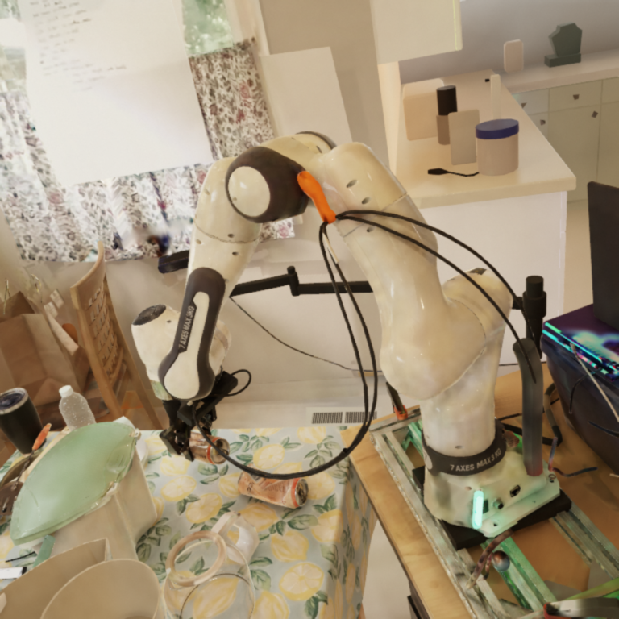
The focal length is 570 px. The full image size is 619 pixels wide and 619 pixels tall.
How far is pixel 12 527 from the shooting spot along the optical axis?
3.232 ft

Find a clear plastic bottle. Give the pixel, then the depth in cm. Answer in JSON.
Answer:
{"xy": [80, 409], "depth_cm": 137.6}

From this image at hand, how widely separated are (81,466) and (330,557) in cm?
48.3

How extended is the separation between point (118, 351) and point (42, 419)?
0.39 meters

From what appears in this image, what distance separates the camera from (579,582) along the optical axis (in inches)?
33.89

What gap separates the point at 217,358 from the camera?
1027 mm

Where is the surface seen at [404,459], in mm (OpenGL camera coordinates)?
(180, -284, -1093)

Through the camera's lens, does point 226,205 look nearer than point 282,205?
No

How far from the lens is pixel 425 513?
975 millimetres

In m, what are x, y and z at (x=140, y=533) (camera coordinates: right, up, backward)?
(-0.346, -0.459, -1.177)

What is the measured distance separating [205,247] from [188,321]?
0.407 ft

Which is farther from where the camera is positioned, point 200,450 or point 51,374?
point 51,374

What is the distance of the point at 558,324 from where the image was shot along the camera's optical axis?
103.0 cm

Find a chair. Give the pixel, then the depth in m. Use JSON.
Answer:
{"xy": [105, 375], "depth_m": 2.140}

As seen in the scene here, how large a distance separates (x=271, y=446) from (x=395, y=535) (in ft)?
1.42

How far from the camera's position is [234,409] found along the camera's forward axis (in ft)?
8.99

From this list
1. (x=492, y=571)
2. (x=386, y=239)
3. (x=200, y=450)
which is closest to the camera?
(x=386, y=239)

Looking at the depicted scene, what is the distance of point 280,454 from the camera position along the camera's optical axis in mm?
1316

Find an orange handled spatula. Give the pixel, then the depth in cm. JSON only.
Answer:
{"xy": [16, 485], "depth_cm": 129.6}

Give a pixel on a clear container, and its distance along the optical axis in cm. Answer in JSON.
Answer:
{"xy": [192, 593], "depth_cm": 91.1}

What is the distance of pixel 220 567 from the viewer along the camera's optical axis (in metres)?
0.92
